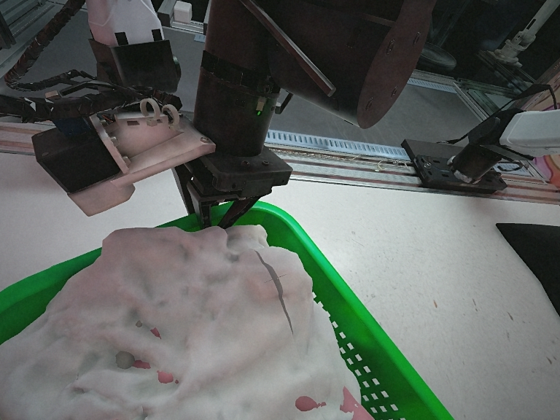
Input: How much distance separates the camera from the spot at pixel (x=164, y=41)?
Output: 29.6cm
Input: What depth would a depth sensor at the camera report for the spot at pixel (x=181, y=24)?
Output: 71.9cm
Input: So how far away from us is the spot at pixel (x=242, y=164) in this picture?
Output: 18.0cm
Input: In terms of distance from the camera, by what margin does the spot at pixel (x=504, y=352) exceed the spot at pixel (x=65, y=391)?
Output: 21.3cm
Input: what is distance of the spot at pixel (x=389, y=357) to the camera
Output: 20.9cm
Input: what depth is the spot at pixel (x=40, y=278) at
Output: 18.2cm
